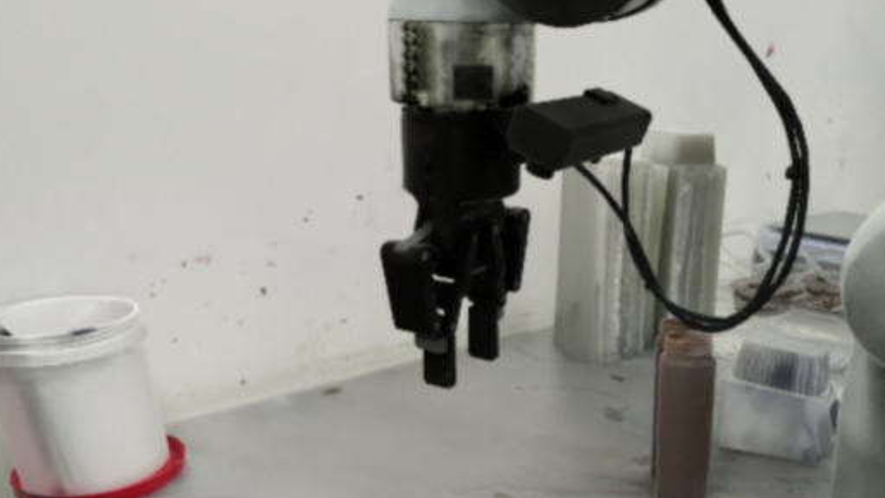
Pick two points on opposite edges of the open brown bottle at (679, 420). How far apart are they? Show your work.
Physical size ≈ 5.7 cm
Opposite edges: (657, 419), (712, 422)
Apparent size = √((712 − 657)² + (422 − 419)²) = 55 px
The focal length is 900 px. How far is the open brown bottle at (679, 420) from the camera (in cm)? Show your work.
Distance from the camera = focal length × physical size ÷ apparent size = 900 × 5.7 ÷ 55 = 93.3 cm
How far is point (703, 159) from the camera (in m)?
1.456
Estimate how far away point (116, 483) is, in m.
0.993
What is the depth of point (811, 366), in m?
1.076
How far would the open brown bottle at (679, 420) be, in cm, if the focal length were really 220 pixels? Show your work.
Distance from the camera = focal length × physical size ÷ apparent size = 220 × 5.7 ÷ 55 = 22.8 cm
